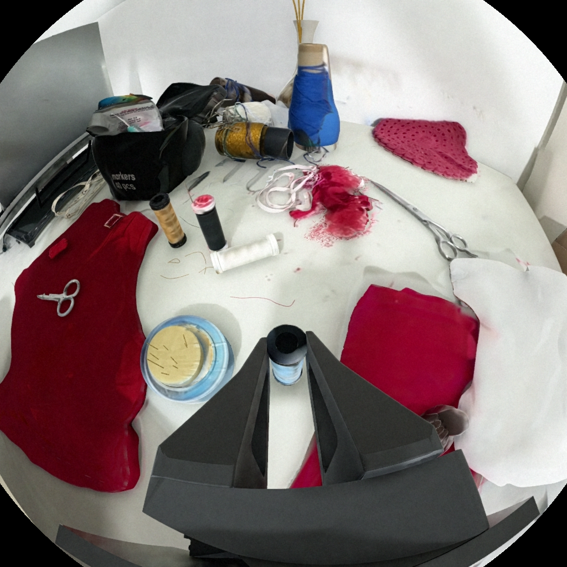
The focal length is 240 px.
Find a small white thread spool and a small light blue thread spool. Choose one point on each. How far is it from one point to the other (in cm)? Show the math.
Small white thread spool: at (258, 247), depth ≈ 19.8 cm
Small light blue thread spool: at (287, 365), depth ≈ 10.2 cm
Offset in the image plane ≈ 7.1 cm
Depth offset = 19.8 − 10.2 = 9.6 cm
Distance = √(offset in the image plane² + depth offset²) = √(7.1² + 9.6²) = 11.9 cm
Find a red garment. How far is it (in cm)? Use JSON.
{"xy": [53, 395], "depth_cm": 11.9}
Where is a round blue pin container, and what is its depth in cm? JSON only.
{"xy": [194, 376], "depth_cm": 13.8}
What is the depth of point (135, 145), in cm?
20.8
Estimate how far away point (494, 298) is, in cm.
13.3
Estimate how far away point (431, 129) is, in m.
0.34
